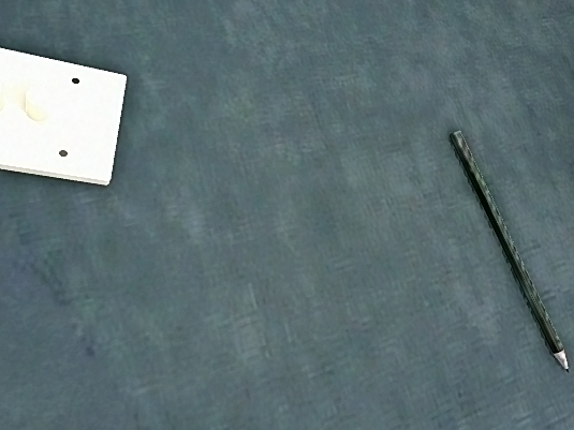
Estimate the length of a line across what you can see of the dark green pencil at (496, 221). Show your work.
True size ≈ 17.8 cm
Opposite edges: (454, 132), (568, 372)
Size in the image = √((568 − 454)² + (372 − 132)²) = 266 px
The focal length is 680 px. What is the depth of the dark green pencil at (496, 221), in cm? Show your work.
Depth = focal length × true size ÷ size in the image = 680 × 17.8 ÷ 266 = 45.5 cm
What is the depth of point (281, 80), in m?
0.415
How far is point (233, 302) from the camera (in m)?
0.373
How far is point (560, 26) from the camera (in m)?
0.530
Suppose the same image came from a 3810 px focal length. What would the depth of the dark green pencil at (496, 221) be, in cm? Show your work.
Depth = focal length × true size ÷ size in the image = 3810 × 17.8 ÷ 266 = 255.0 cm
